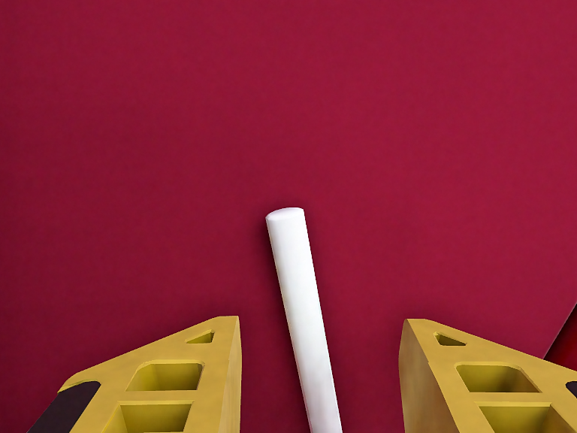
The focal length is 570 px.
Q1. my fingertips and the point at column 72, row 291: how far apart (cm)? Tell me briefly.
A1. 5.5 cm.

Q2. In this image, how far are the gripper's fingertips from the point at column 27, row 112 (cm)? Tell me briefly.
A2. Around 7.4 cm, I'd say.

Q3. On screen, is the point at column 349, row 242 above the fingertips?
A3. Yes.

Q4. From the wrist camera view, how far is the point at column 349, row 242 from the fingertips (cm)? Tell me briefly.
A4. About 2.2 cm from the point at column 349, row 242.

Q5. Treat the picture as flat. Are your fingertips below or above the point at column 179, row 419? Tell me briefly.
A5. The fingertips appear above the point at column 179, row 419 in the picture.

